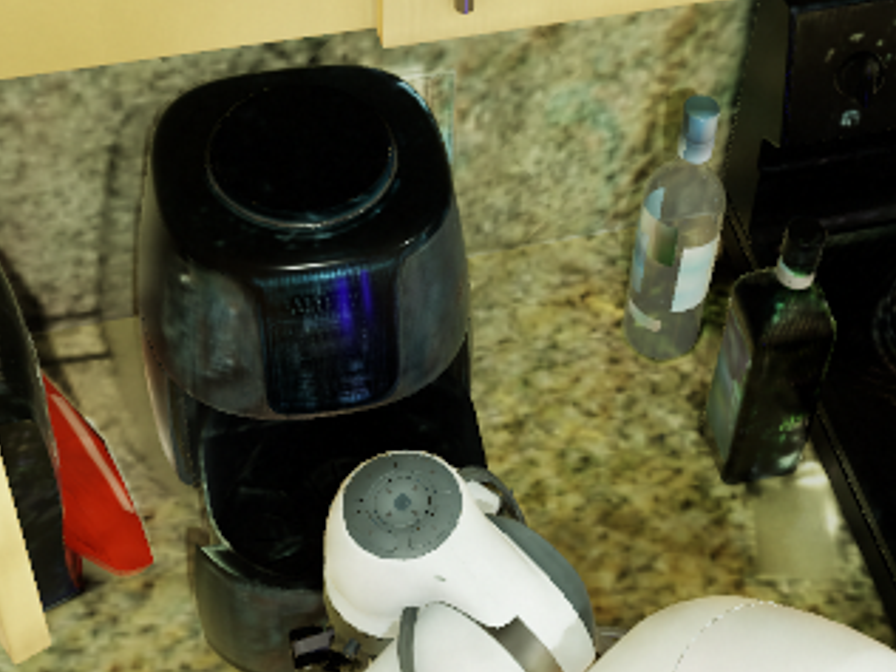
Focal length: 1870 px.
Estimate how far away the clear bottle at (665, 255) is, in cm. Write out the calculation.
True span ≈ 7.5 cm
Endpoints: (632, 249), (714, 265)
Apparent span = √((714 - 632)² + (265 - 249)²) = 84 px
Distance from the camera = focal length × true span / apparent span = 1870 × 7.5 / 84 = 167.0 cm
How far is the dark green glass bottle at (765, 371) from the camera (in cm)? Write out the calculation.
True span ≈ 9.4 cm
Endpoints: (717, 360), (821, 384)
Apparent span = √((821 - 717)² + (384 - 360)²) = 107 px
Distance from the camera = focal length × true span / apparent span = 1870 × 9.4 / 107 = 164.3 cm
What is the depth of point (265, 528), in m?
1.547
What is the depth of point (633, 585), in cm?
160.3
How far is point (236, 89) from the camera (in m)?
1.489
